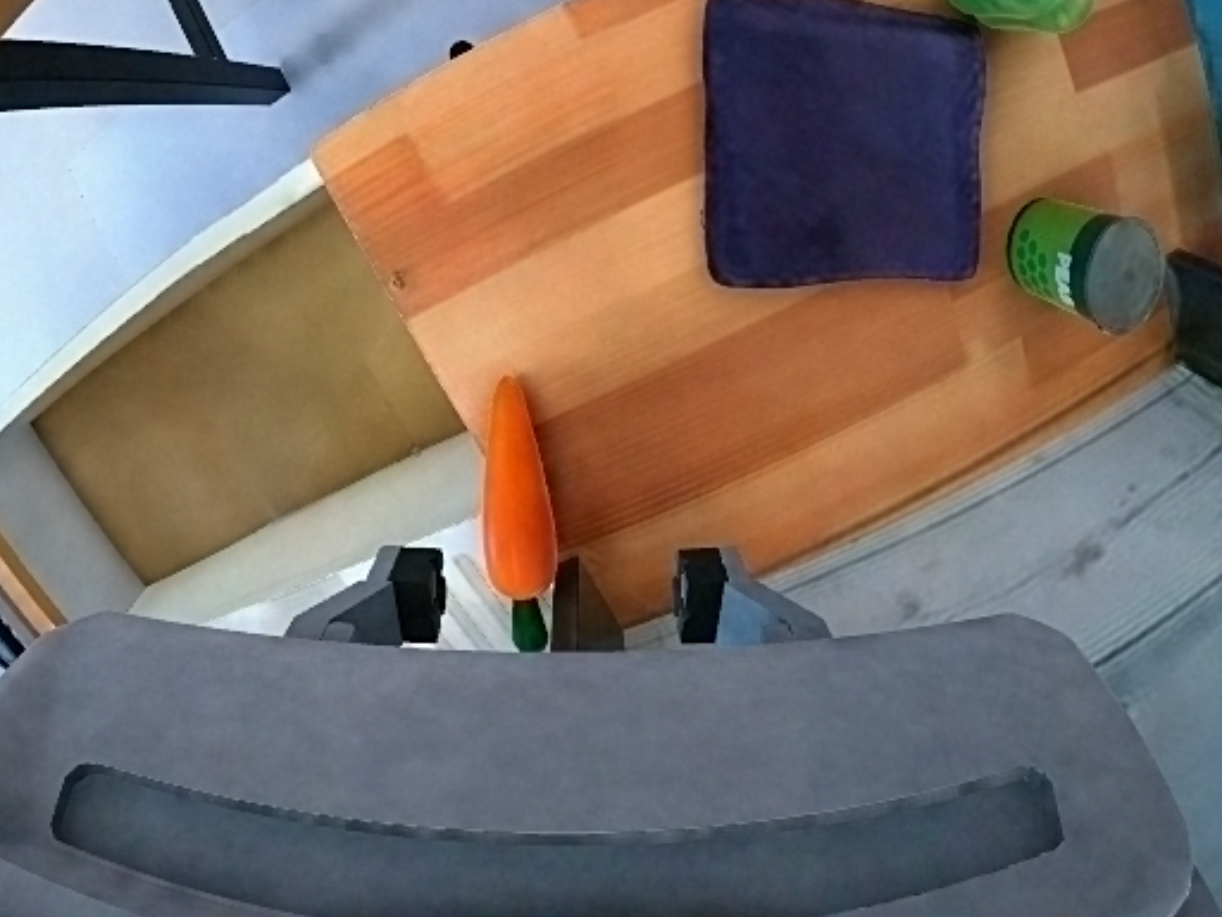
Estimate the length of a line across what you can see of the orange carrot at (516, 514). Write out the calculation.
Actual size: about 2.7 cm
Opposite edges: (481, 518), (552, 510)
Size in the image = sqrt((552 - 481)^2 + (518 - 510)^2) = 71 px
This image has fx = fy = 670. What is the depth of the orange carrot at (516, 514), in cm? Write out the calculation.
Distance = focal length * actual size / size in the image = 670 * 2.7 / 71 = 25.5 cm
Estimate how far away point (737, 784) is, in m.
0.077
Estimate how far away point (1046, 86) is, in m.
0.200
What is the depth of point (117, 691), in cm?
8.5
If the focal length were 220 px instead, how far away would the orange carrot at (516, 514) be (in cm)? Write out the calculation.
Distance = focal length * actual size / size in the image = 220 * 2.7 / 71 = 8.4 cm
